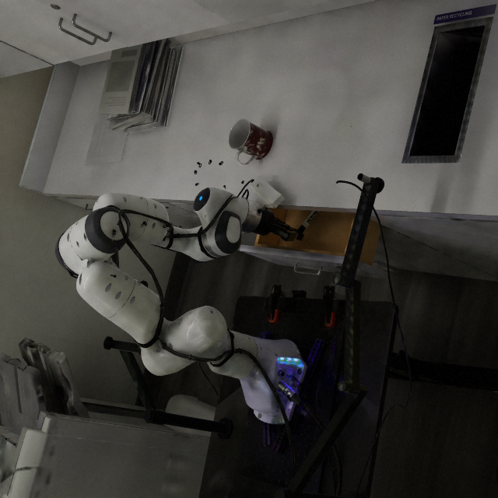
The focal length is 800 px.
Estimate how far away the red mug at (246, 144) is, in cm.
232.6
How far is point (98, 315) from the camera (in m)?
3.636
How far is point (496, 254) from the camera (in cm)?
209.2
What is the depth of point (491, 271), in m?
2.375
